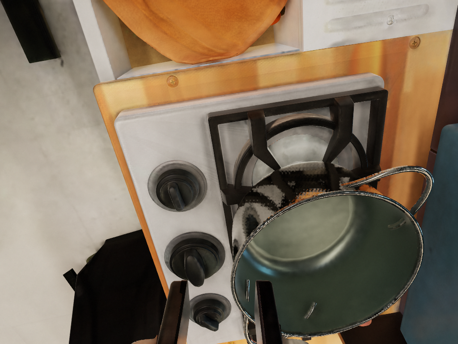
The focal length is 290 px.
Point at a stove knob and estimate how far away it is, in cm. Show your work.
Position in the image: (204, 264)
Edges: (173, 247), (215, 271)
Span in pixels = sqrt((215 - 173)**2 + (271 - 247)**2) = 48 px
Actual span ~ 4.8 cm
Depth = focal length * actual span / span in pixels = 290 * 4.8 / 48 = 29.0 cm
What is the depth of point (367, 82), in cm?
22.4
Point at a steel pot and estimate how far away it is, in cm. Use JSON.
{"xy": [337, 231], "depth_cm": 25.9}
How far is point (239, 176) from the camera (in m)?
0.23
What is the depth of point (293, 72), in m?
0.23
